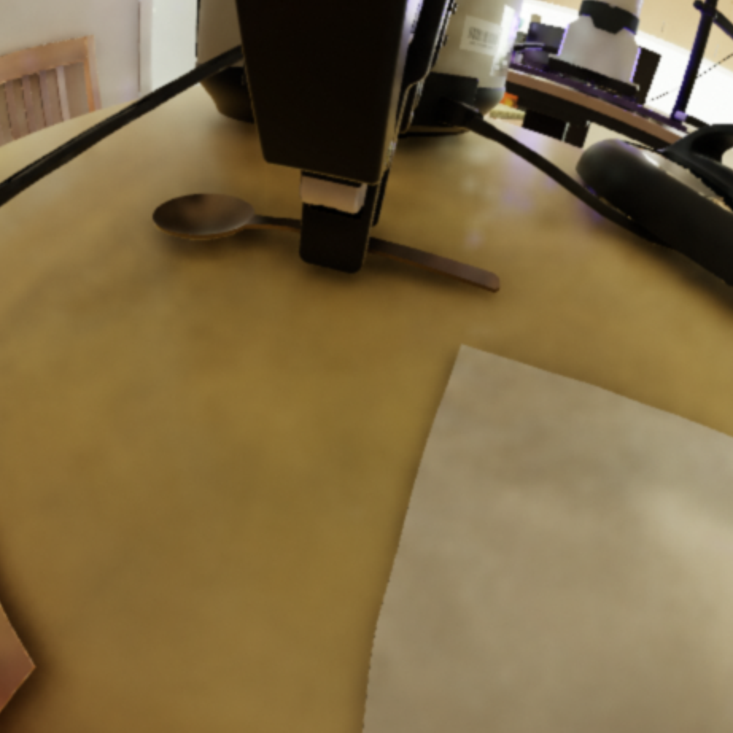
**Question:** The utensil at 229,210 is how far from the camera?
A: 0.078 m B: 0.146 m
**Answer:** B: 0.146 m

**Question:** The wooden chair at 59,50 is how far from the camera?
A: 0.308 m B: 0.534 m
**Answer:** B: 0.534 m

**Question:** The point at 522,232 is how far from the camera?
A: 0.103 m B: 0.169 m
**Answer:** B: 0.169 m

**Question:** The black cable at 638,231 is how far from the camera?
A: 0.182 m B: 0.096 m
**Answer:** A: 0.182 m

